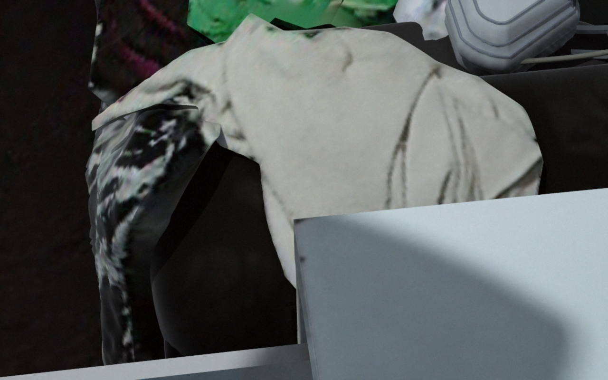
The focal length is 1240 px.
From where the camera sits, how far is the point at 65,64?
70.94 inches

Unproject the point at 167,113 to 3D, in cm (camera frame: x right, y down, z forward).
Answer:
(-10.0, -5.6, 90.9)

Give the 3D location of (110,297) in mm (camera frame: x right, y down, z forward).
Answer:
(-153, 85, 979)

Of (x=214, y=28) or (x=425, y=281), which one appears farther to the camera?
(x=214, y=28)

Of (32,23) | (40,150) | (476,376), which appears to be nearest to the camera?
(476,376)

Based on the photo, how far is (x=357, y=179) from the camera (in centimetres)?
82.8

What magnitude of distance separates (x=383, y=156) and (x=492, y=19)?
174mm

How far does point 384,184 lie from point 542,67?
25.8 centimetres

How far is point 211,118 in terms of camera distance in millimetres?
892

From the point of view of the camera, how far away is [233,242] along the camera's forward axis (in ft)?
2.82

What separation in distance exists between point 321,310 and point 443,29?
0.53 metres

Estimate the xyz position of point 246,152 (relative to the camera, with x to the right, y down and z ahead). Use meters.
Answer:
(-0.041, -0.027, 0.892)

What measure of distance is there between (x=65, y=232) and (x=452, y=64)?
74.9 cm

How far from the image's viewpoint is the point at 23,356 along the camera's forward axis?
1490 mm

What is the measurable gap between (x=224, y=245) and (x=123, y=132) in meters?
0.26

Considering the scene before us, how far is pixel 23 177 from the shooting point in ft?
5.47

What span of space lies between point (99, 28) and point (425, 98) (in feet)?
1.53

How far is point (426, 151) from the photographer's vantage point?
85.7 centimetres

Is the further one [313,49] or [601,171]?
[313,49]

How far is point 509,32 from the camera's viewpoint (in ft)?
3.12

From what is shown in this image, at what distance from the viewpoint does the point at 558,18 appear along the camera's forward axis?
96.9 centimetres

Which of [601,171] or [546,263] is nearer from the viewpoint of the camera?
[546,263]

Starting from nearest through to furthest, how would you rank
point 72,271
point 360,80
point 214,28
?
point 360,80 → point 214,28 → point 72,271
